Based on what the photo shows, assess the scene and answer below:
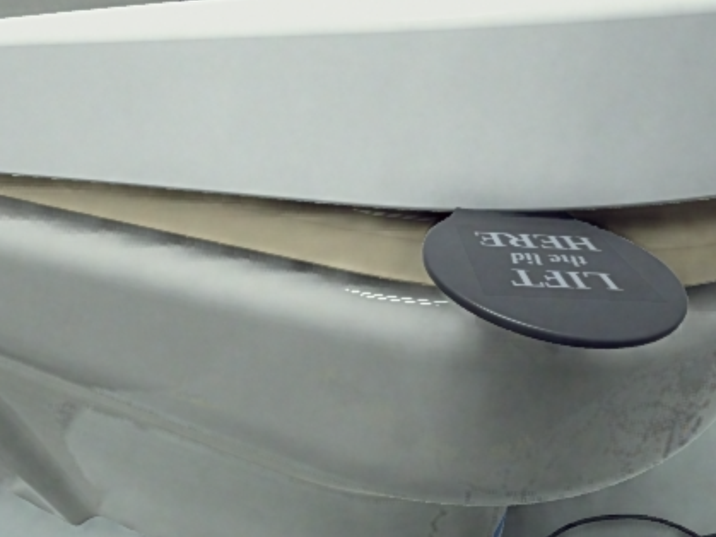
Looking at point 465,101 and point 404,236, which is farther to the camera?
point 404,236

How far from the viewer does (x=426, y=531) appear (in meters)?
0.276

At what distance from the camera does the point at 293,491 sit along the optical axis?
0.813 ft

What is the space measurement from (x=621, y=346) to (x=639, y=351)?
0.225ft

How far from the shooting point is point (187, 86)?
0.114 m

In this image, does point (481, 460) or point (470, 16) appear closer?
point (470, 16)

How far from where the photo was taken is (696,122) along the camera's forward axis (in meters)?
0.087

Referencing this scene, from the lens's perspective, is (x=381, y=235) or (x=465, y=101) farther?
(x=381, y=235)

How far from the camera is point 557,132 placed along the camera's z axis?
0.089 m

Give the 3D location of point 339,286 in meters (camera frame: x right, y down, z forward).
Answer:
(-0.005, 0.006, 0.130)

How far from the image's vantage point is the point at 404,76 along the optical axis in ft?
0.304

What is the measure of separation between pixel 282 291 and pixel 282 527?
238 mm

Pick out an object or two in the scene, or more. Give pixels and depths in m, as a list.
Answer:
- white toilet lid (547,70): 0.086 m

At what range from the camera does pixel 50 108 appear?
13.6 centimetres

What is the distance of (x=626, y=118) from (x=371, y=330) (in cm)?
7.7

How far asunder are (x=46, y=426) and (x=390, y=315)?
0.358m

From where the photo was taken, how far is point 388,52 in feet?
0.303

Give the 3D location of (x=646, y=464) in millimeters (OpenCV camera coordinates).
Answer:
(107, 73, 155)
